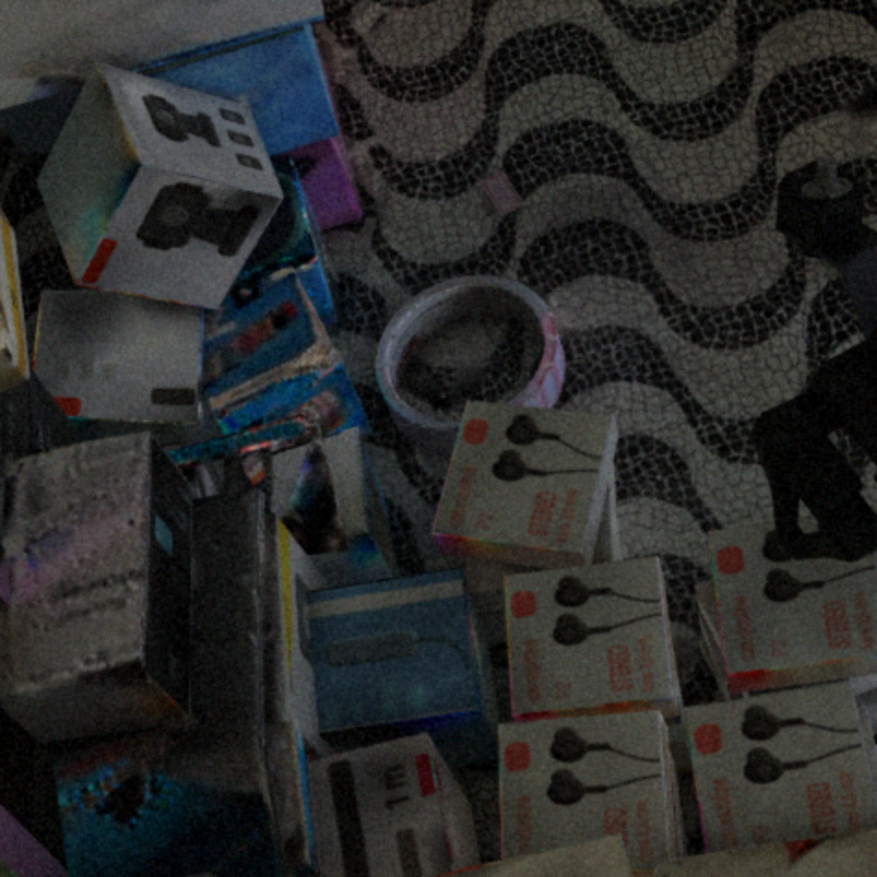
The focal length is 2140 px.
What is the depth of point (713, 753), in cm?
95.2
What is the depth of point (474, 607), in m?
1.056
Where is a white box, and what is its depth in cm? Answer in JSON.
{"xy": [119, 169], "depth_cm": 105.1}
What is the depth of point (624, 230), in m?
1.206
